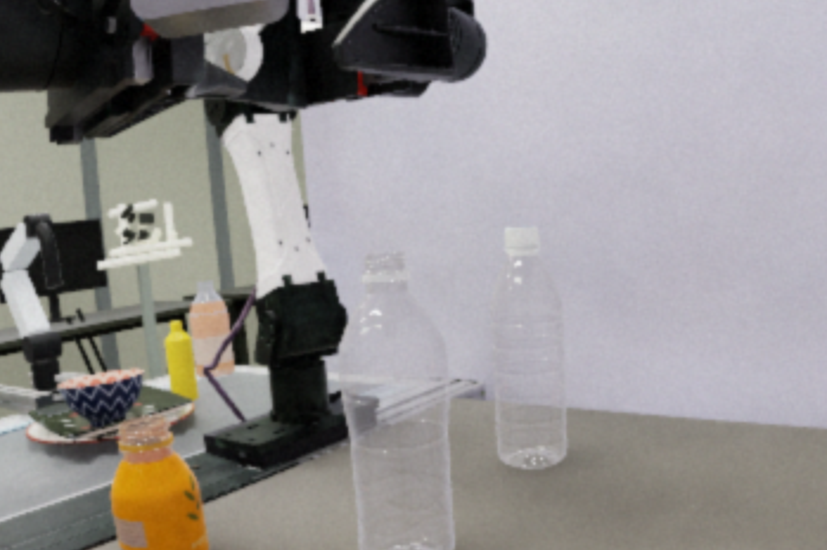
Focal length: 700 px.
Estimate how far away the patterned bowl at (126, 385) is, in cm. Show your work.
Real span ≈ 8.8 cm
Opposite edges: (68, 406), (139, 391)
Apparent span = sqrt((139 - 68)^2 + (406 - 391)^2) = 73 px
Distance from the camera = focal length * real span / apparent span = 700 * 8.8 / 73 = 84.4 cm
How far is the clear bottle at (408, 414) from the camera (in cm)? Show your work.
Real span ≈ 6.2 cm
Opposite edges: (346, 416), (447, 413)
Apparent span = sqrt((447 - 346)^2 + (416 - 413)^2) = 101 px
Distance from the camera = focal length * real span / apparent span = 700 * 6.2 / 101 = 43.0 cm
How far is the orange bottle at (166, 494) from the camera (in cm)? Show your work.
Real span ≈ 6.2 cm
Opposite edges: (111, 506), (198, 488)
Apparent span = sqrt((198 - 111)^2 + (506 - 488)^2) = 89 px
Distance from the camera = focal length * real span / apparent span = 700 * 6.2 / 89 = 48.8 cm
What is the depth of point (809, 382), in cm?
67.8
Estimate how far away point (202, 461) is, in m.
0.719
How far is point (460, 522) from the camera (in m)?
0.522
